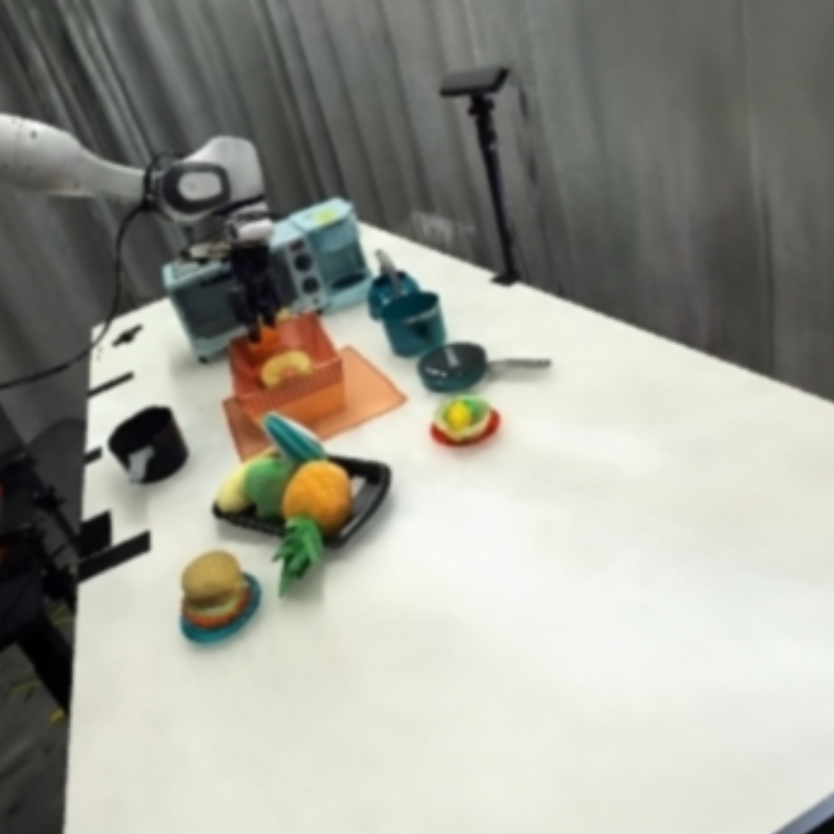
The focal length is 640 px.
required jaw opening for the pot seen at (149, 449): 10.8 centimeters.
nearest to cam (the orange cloth napkin seen at (369, 386)|the orange pineapple plush seen at (318, 507)): The orange pineapple plush.
